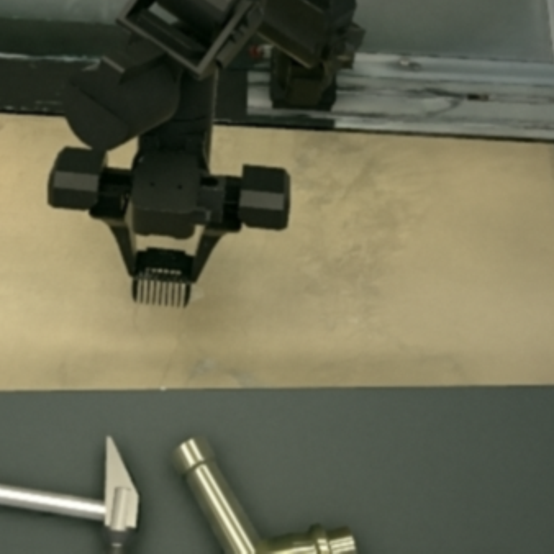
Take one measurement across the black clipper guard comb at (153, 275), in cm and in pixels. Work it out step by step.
Real size ≈ 4.8 cm
Endpoints: (133, 273), (191, 280)
Apparent size = √((191 - 133)² + (280 - 273)²) = 58 px
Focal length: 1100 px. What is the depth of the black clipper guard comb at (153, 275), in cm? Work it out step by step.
Depth = focal length × real size / apparent size = 1100 × 4.8 / 58 = 91.0 cm
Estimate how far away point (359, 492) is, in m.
0.61
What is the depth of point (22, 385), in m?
0.94
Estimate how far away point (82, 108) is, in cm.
74.2
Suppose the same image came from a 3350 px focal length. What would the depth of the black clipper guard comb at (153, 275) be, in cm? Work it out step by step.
Depth = focal length × real size / apparent size = 3350 × 4.8 / 58 = 277.2 cm
